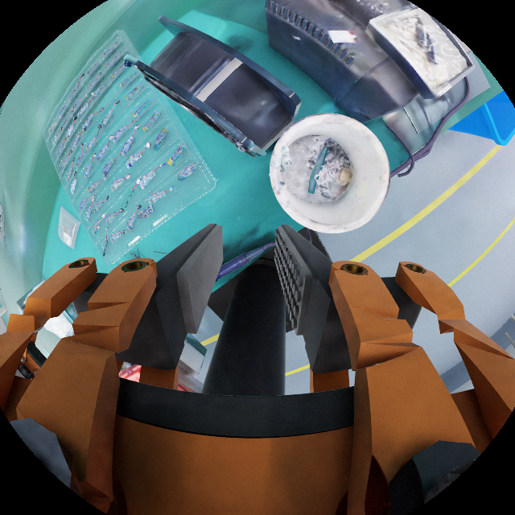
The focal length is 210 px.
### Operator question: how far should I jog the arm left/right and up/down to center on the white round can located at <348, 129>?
right 7.1 cm, then up 7.7 cm

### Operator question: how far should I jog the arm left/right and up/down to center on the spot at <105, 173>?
left 19.9 cm, then up 6.7 cm

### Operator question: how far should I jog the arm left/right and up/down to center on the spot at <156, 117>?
left 10.9 cm, then up 12.2 cm

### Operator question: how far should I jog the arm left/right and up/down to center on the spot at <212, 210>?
left 4.4 cm, then up 0.4 cm

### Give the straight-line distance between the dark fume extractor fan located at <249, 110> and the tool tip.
7.6 cm

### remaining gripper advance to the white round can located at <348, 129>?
3.5 cm

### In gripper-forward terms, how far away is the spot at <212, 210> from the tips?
12.8 cm

